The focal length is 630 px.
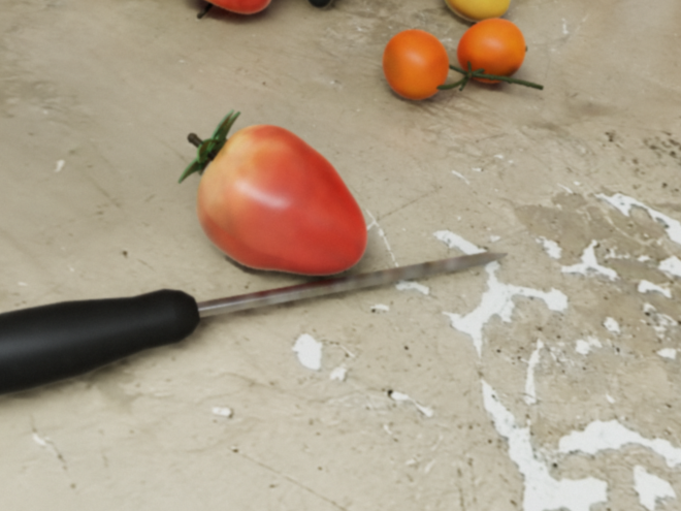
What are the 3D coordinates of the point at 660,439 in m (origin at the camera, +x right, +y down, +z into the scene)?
(0.127, 0.073, 0.238)

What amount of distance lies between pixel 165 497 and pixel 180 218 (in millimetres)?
137

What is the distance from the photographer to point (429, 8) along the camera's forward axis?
0.48 meters

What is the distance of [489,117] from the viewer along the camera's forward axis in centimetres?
38.6

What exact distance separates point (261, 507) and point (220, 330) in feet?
0.25

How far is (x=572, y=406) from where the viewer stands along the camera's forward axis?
0.25 m

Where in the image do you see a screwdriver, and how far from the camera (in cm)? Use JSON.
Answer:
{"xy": [56, 334], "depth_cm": 22.0}

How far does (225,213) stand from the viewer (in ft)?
0.82

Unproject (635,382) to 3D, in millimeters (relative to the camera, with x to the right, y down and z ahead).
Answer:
(125, 54, 256)

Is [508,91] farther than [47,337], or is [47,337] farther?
[508,91]

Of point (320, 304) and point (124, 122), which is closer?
point (320, 304)

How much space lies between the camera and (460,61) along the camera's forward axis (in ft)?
1.32

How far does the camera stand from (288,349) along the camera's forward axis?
10.06 inches

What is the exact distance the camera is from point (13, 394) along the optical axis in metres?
0.23

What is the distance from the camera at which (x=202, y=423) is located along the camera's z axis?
230mm

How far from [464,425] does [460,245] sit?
0.328 ft

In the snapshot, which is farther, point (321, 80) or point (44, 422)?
point (321, 80)

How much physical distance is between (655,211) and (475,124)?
11.5 cm
